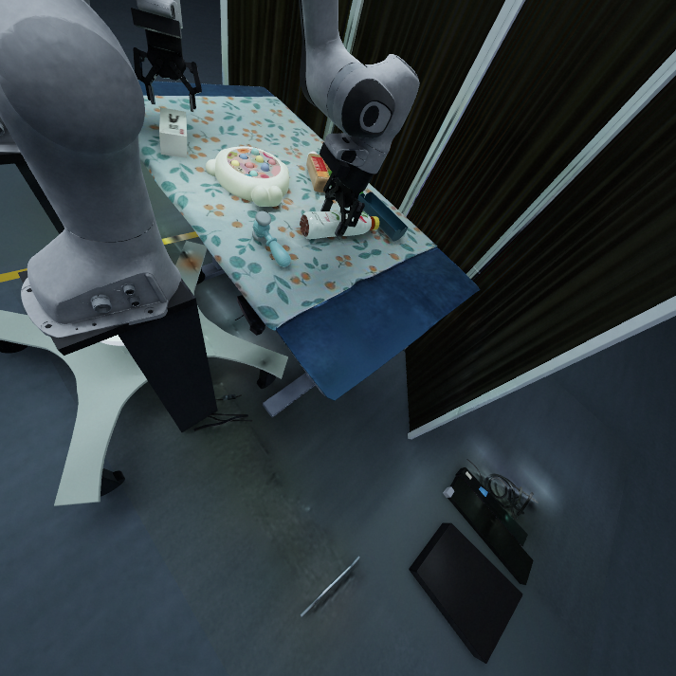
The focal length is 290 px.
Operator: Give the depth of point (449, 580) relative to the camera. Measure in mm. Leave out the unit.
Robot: 1016
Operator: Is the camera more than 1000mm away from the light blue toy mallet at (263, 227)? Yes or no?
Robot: no
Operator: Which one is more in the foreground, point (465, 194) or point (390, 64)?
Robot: point (390, 64)
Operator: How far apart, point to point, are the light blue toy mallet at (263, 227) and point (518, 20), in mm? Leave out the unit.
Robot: 1028
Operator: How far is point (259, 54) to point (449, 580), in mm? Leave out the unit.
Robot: 2200
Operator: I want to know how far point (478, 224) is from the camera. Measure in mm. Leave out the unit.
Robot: 1056
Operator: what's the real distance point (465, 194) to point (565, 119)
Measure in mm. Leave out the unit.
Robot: 355
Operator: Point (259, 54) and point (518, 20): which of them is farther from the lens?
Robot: point (259, 54)
